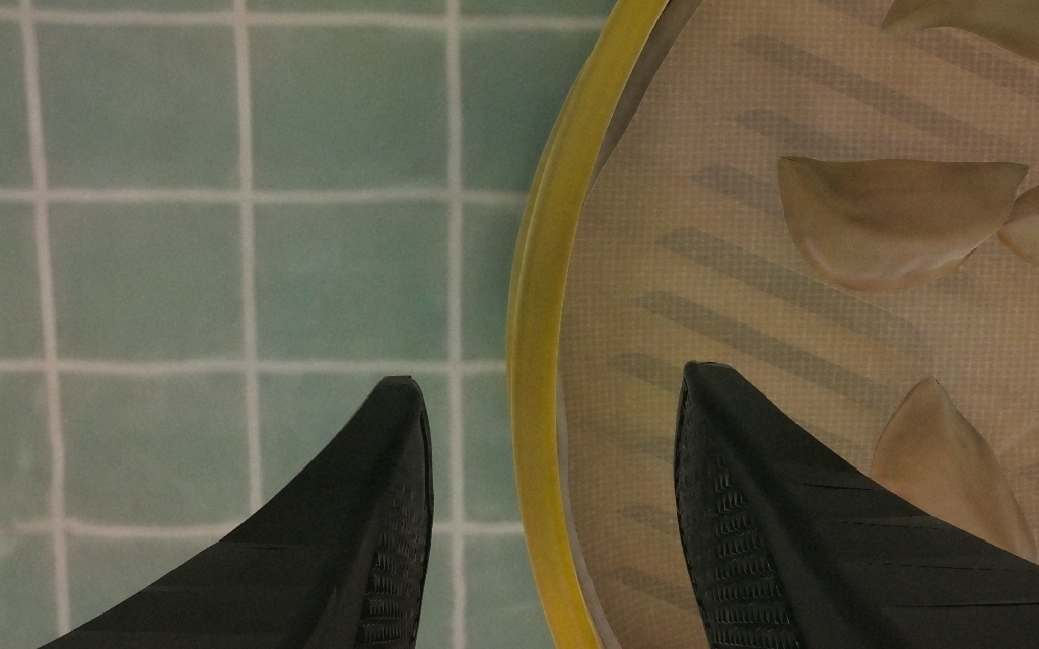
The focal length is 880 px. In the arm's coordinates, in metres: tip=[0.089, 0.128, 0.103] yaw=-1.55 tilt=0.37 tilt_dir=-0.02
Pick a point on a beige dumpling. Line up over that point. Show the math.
Beige dumpling: at (942, 209)
Where the gripper would land: (542, 407)
Gap right in the image: about 0.077 m
Gap up in the image: about 0.027 m
Image right, in the arm's axes = (cos(yaw), sin(yaw)) = (cos(-1.55), sin(-1.55)) = (0.021, -1.000)
Image up, in the arm's axes = (-sin(yaw), cos(yaw)) = (1.000, 0.021)
Move = gap right * image right + gap up * image up = 0.077 * (0.021, -1.000) + 0.027 * (1.000, 0.021) = (0.029, -0.076) m
Target = tip + move = (0.089, 0.128) + (0.029, -0.076) = (0.118, 0.052) m
Length of the move = sqrt(0.029^2 + (-0.076)^2) = 0.081 m
Lined up before the move (within 0.02 m)? 0.081 >= 0.02, so no
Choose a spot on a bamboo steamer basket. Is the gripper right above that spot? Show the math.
Bamboo steamer basket: at (563, 167)
Where the gripper would land: (542, 407)
Gap right in the image: about 0.005 m
Gap up in the image: about 0.036 m
Image right, in the arm's axes = (cos(yaw), sin(yaw)) = (cos(-1.55), sin(-1.55)) = (0.021, -1.000)
Image up, in the arm's axes = (-sin(yaw), cos(yaw)) = (1.000, 0.021)
Move = gap right * image right + gap up * image up = 0.005 * (0.021, -1.000) + 0.036 * (1.000, 0.021) = (0.036, -0.004) m
Target = tip + move = (0.089, 0.128) + (0.036, -0.004) = (0.125, 0.124) m
Length of the move = sqrt(0.036^2 + (-0.004)^2) = 0.036 m
Lined up (within 0.02 m)? 0.036 >= 0.02, so no
